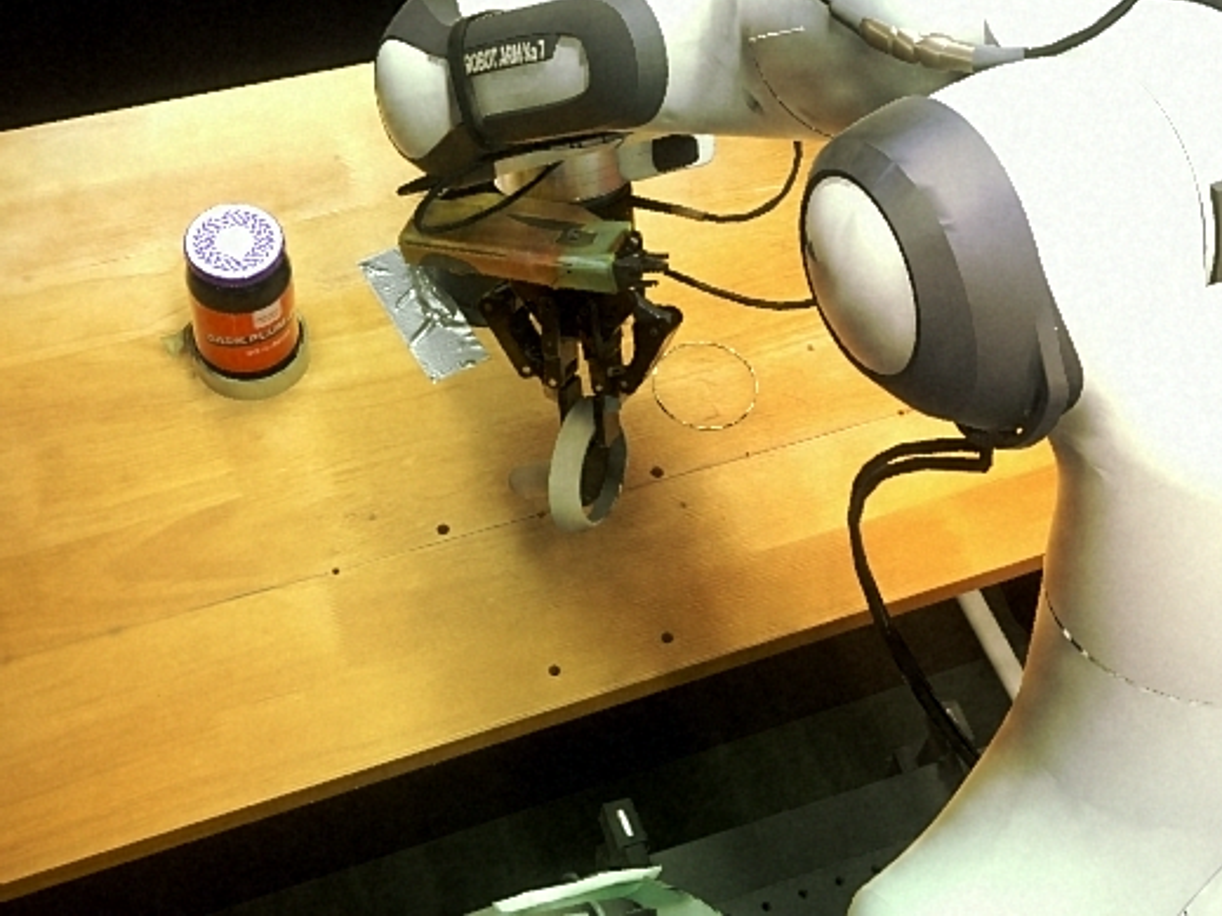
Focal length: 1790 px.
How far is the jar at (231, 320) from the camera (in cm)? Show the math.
True span ≈ 7.0 cm
Opposite edges: (193, 326), (296, 311)
Apparent span = √((296 − 193)² + (326 − 311)²) = 104 px
Depth = focal length × true span ÷ apparent span = 1790 × 7.0 ÷ 104 = 120.5 cm
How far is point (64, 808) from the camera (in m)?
1.097
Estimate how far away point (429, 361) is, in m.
1.324
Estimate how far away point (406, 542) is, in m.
1.235
